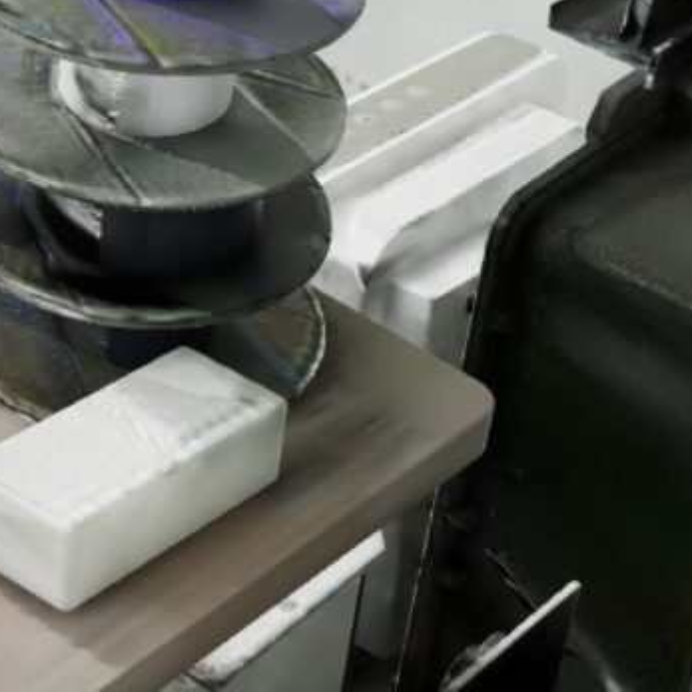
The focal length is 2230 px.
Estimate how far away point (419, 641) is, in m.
1.795
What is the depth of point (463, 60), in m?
2.044
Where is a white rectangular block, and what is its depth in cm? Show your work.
Location: (198, 431)
Edge pixels: (77, 401), (169, 546)
Apparent size = √((169 − 77)² + (546 − 401)²) = 172 px
Actual size ≈ 8.0 cm
Distance from the camera = focal length × actual size ÷ apparent size = 2230 × 8.0 ÷ 172 = 103.7 cm
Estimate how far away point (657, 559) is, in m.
1.628
